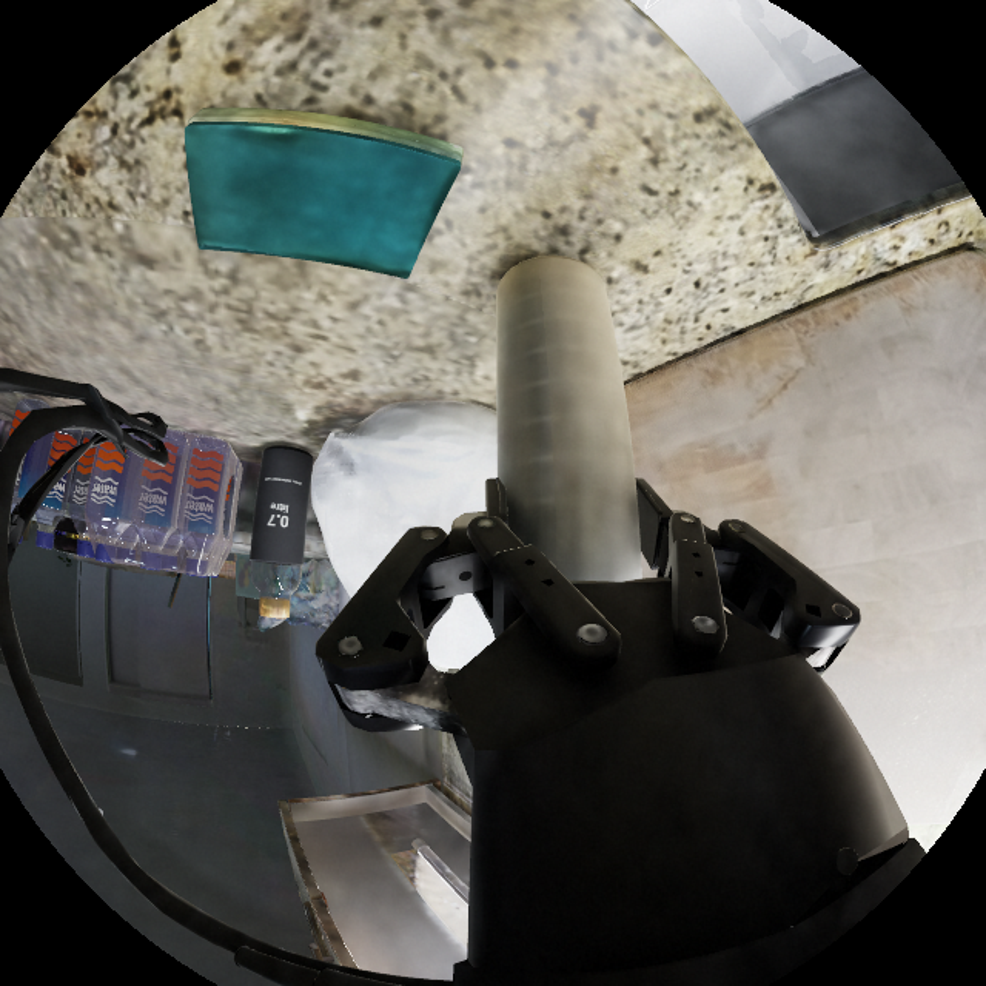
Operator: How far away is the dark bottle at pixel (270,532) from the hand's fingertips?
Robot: The fingertips are 0.403 meters from the dark bottle at pixel (270,532).
